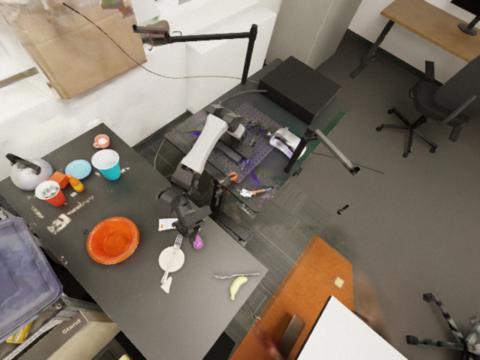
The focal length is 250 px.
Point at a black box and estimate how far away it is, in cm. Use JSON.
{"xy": [294, 87], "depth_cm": 146.3}
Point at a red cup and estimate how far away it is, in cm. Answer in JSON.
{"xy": [58, 196], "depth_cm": 95.5}
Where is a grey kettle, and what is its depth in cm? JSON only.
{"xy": [27, 180], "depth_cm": 97.9}
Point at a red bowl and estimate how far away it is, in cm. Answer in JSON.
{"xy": [104, 250], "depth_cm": 95.7}
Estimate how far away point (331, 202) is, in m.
2.116
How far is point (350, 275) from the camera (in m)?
1.821
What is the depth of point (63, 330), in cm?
87.0
